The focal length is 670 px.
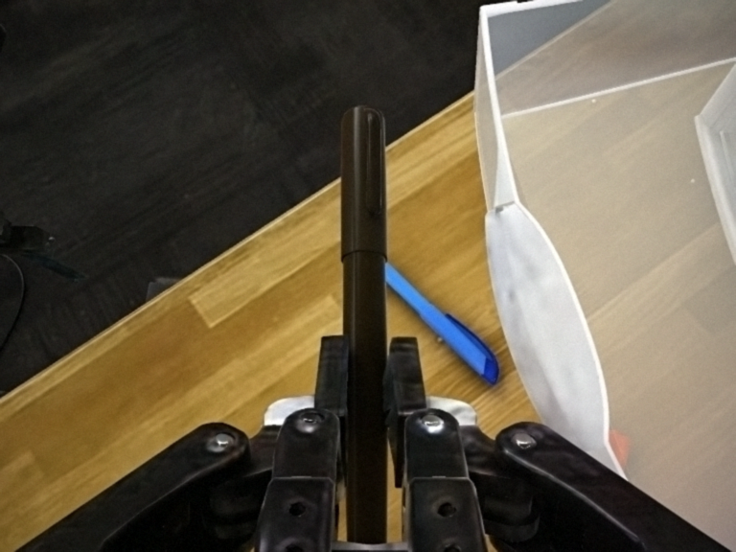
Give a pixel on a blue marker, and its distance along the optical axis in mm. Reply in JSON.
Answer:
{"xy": [404, 287], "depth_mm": 424}

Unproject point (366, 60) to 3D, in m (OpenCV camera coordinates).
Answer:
(-0.003, -0.451, 1.403)

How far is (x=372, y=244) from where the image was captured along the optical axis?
0.199 m

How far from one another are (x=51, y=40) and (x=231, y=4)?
405mm

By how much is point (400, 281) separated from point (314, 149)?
959mm

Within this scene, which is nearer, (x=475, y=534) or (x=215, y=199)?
(x=475, y=534)

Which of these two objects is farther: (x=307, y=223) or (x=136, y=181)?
(x=136, y=181)

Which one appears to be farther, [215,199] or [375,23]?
[375,23]

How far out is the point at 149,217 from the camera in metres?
1.314

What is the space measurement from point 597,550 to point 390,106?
1301mm

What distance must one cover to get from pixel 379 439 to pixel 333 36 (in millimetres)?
1370

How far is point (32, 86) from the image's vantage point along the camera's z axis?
56.60 inches

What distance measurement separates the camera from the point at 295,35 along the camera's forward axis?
1436mm

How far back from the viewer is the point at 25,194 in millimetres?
1350

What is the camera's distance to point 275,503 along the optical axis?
11.5 centimetres

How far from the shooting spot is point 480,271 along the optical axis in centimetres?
43.4

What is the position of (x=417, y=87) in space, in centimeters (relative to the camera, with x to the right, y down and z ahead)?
(10.1, -38.6, 137.3)

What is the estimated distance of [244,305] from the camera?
1.436ft
